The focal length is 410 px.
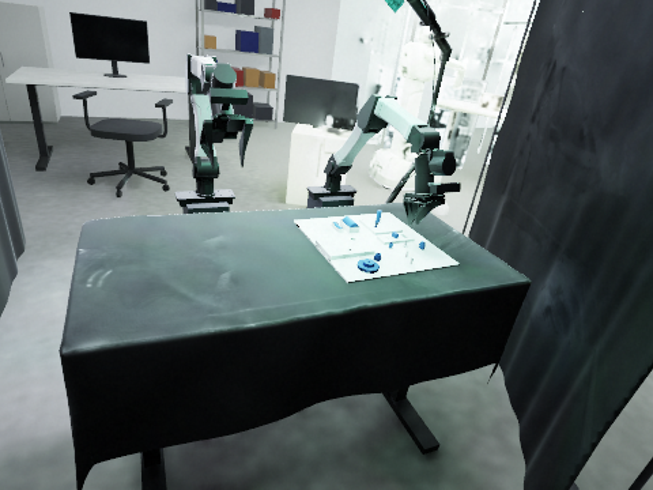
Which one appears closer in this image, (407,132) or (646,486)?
(407,132)

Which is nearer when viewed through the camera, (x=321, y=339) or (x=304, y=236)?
(x=321, y=339)

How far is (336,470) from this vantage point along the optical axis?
1.42 metres

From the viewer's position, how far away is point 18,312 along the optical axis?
74.59 inches

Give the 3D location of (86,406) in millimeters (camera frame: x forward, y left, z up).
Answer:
(798, 469, -316)

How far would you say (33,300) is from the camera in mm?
1983

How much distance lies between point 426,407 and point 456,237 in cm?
75.2

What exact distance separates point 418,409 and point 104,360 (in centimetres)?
130.5

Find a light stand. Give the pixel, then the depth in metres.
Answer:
(423, 10), 1.237 metres

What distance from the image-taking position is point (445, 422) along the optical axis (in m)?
1.66

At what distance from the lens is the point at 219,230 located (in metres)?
1.26

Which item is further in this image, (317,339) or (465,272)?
(465,272)

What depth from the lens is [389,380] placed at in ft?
3.75

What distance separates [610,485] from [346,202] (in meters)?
1.40

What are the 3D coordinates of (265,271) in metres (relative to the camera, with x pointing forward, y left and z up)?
(1.087, 0.159, -0.070)

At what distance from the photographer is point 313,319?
94.3 centimetres

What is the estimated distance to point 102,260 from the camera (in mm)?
1034

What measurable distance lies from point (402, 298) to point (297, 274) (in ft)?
0.91

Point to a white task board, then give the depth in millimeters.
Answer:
(335, 241), 1249 millimeters
